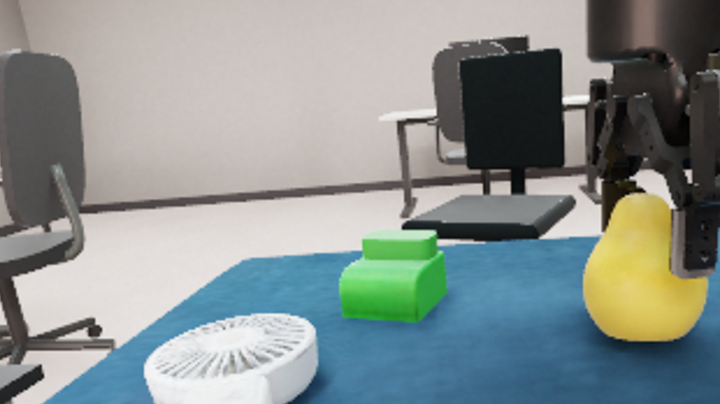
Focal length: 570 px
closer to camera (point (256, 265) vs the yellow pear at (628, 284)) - The yellow pear at (628, 284).
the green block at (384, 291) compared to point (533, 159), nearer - The green block at (384, 291).
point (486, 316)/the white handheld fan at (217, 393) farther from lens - Point (486, 316).
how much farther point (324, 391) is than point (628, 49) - 1.8 in.
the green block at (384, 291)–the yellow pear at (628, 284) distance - 6.8 in.
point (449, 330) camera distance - 14.9 in.
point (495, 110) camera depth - 82.9 in.
